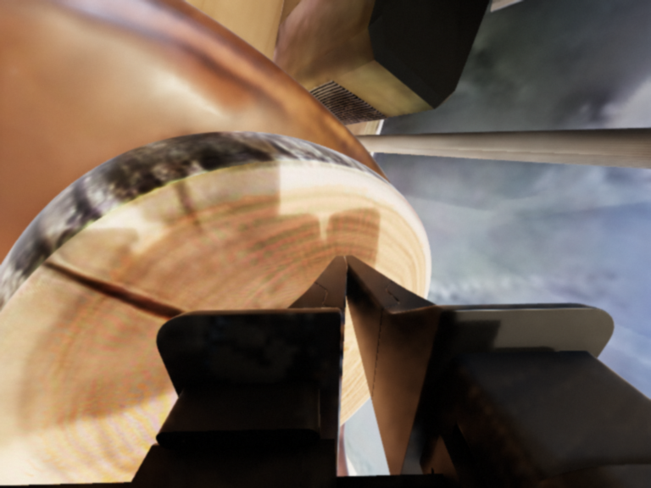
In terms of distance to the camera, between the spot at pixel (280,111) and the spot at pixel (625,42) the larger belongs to the spot at pixel (625,42).
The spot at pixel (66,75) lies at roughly 13 cm from the camera.
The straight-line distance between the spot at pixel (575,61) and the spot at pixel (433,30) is 29 cm.
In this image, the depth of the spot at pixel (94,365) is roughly 11 cm.
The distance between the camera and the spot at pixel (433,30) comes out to 30 cm.
